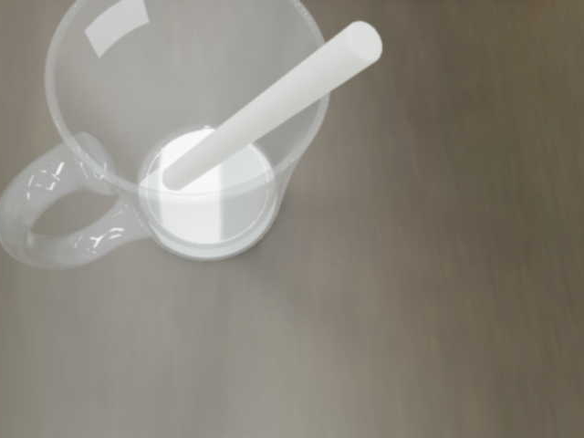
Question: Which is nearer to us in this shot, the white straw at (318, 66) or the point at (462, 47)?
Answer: The white straw at (318, 66) is closest.

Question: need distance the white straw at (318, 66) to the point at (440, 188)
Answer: Close to 5.5 inches.

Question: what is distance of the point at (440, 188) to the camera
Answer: About 11.7 inches from the camera.

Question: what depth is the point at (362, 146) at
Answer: Roughly 11.8 inches from the viewpoint.

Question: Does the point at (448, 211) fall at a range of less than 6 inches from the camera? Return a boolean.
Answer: False

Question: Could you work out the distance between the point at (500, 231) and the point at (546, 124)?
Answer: ~2.5 inches

